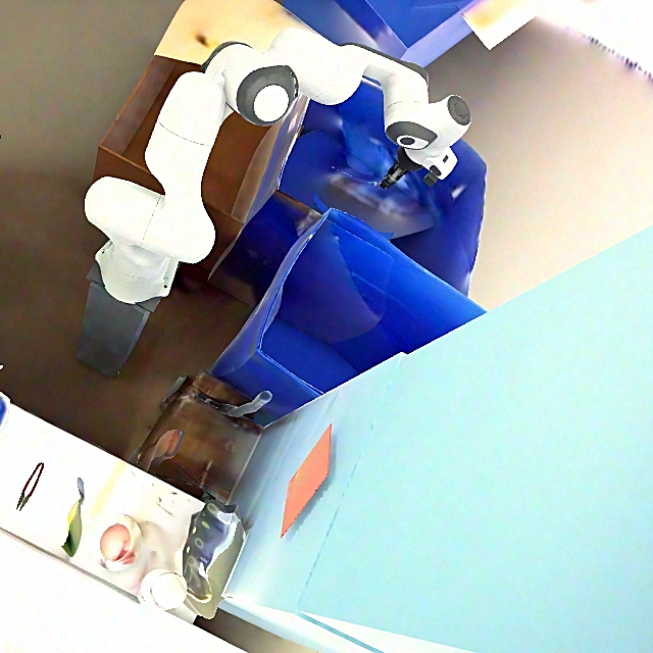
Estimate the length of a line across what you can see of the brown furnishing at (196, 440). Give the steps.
Real size ~ 29.4 cm
Opposite edges: (176, 481), (225, 383)
Apparent size = sqrt((225 - 176)**2 + (481 - 383)**2) = 110 px
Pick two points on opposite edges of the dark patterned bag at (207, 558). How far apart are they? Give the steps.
Real size ~ 22.6 cm
Opposite edges: (191, 612), (224, 505)
Apparent size = sqrt((224 - 191)**2 + (612 - 505)**2) = 112 px
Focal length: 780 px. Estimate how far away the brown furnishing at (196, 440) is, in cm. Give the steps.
Distance from the camera = focal length * real size / apparent size = 780 * 29.4 / 110 = 208.5 cm
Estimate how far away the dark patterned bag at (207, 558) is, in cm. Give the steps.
Distance from the camera = focal length * real size / apparent size = 780 * 22.6 / 112 = 157.4 cm
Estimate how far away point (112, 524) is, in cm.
164.5
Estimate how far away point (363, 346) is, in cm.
264.2
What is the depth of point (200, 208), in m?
1.502
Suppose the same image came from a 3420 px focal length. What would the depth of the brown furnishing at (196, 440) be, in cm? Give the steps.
Distance from the camera = focal length * real size / apparent size = 3420 * 29.4 / 110 = 914.1 cm
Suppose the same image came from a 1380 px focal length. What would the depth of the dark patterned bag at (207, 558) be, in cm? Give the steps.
Distance from the camera = focal length * real size / apparent size = 1380 * 22.6 / 112 = 278.5 cm
